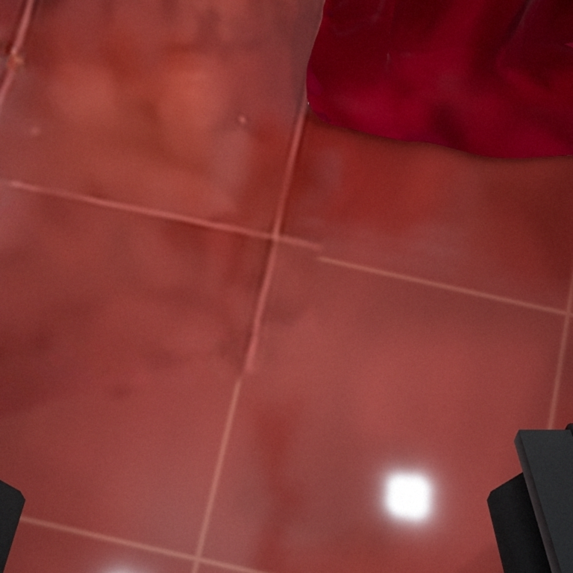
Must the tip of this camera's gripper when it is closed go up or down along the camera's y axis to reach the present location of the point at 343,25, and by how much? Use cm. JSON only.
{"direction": "up", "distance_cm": 33.1}

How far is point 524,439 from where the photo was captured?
0.09 metres

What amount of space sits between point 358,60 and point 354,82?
3.5cm

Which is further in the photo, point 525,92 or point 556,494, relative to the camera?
point 525,92

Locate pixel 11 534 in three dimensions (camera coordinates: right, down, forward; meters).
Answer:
(-0.044, 0.040, 0.104)

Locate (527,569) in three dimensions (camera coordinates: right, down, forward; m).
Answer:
(0.036, 0.042, 0.095)

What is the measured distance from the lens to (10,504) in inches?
4.12

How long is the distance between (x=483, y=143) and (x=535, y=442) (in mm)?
840

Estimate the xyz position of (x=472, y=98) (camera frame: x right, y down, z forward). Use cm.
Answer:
(24.9, -25.2, 86.1)

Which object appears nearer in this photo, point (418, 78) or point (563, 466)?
point (563, 466)

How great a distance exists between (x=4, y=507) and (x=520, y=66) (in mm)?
928

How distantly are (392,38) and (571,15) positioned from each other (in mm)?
238

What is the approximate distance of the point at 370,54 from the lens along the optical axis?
2.615ft

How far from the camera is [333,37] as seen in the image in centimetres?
78.2

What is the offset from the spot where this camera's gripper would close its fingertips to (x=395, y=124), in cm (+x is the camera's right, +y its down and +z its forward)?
(15.1, -23.5, 74.9)

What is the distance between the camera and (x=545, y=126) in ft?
2.87

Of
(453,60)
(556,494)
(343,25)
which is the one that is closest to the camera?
(556,494)

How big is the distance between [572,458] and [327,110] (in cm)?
80.3

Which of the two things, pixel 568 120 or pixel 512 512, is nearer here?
pixel 512 512

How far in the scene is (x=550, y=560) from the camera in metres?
0.08

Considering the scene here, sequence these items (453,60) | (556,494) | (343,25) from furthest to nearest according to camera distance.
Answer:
(453,60) > (343,25) > (556,494)

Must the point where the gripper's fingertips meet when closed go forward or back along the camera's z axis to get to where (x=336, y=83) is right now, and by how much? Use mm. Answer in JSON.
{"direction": "forward", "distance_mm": 727}

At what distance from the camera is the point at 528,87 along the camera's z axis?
875 millimetres

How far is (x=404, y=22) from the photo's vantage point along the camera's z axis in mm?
824

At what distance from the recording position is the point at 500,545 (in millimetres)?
102

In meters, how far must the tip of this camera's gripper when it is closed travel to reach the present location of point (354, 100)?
0.79

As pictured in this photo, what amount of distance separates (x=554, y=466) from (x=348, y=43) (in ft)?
2.52
